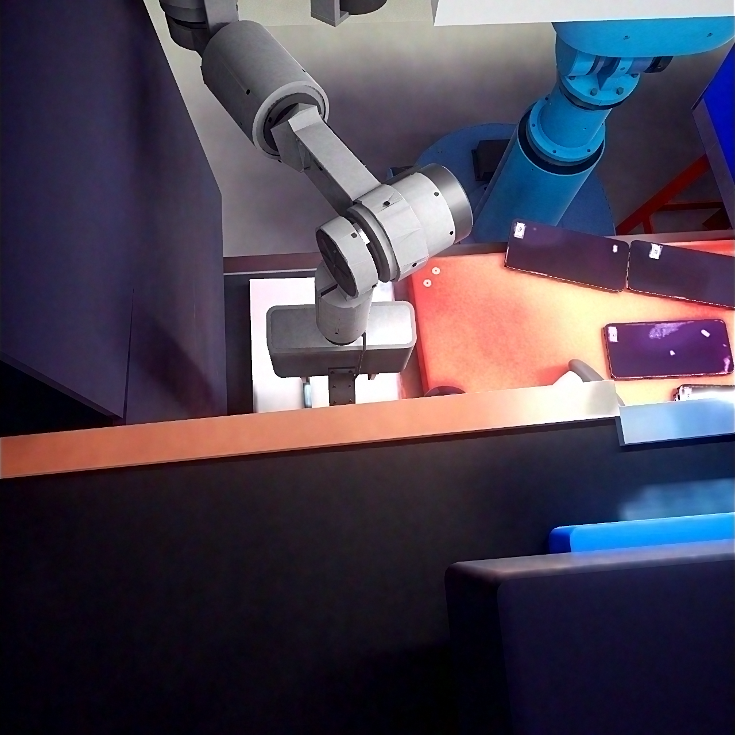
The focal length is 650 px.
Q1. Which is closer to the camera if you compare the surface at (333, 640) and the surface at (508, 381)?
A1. The surface at (333, 640)

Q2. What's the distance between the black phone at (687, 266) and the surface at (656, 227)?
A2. About 40.9 inches

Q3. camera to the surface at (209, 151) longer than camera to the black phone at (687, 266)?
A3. Yes

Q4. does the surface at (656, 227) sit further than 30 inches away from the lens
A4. Yes

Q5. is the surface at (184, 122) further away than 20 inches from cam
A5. Yes

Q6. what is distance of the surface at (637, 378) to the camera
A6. About 34.9 inches

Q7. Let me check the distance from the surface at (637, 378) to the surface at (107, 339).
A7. About 27.2 inches

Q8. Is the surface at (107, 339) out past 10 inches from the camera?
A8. Yes

